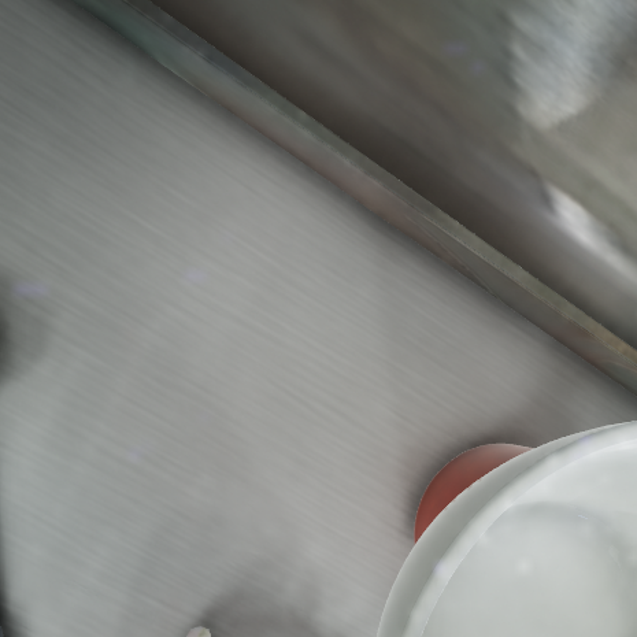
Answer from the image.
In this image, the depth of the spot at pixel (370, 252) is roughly 33.4 cm.
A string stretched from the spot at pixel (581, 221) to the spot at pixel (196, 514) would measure 22.0 cm.
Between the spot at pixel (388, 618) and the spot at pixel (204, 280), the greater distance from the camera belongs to the spot at pixel (204, 280).
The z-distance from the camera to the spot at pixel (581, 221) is 34.7 cm.
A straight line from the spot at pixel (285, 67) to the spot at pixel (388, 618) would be 24.7 cm long.
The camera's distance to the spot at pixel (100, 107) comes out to 31.9 cm.
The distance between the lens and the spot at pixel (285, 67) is 32.8 cm.
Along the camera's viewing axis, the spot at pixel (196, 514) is 31.2 cm out.
